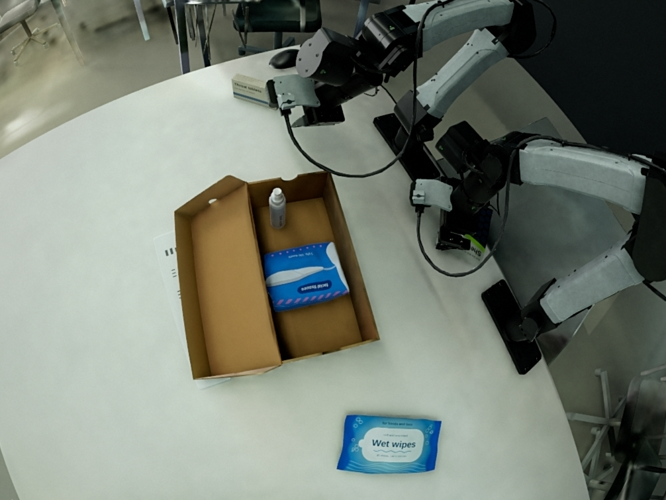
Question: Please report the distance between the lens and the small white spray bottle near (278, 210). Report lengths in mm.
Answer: about 524 millimetres

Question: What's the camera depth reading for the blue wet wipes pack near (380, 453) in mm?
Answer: about 458 millimetres

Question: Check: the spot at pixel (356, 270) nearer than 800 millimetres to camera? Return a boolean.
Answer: true

